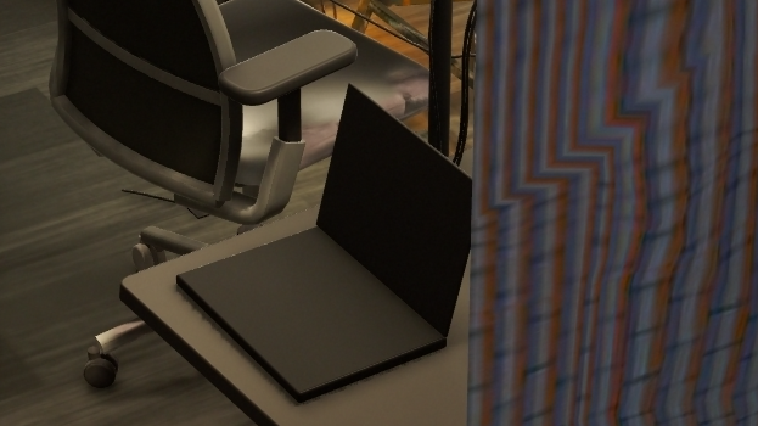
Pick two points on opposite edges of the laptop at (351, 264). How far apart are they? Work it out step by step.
Physical size ≈ 38.0 cm
Edge pixels: (261, 366), (447, 158)
Apparent size = sqrt((447 - 261)^2 + (366 - 158)^2) = 279 px
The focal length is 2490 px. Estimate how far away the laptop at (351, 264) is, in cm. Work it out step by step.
Distance = focal length * physical size / apparent size = 2490 * 38.0 / 279 = 339.1 cm
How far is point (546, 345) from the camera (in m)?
2.36
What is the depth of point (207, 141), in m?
4.12
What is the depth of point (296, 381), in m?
3.34
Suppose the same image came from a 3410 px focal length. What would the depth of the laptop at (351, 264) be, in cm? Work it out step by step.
Distance = focal length * physical size / apparent size = 3410 * 38.0 / 279 = 464.4 cm
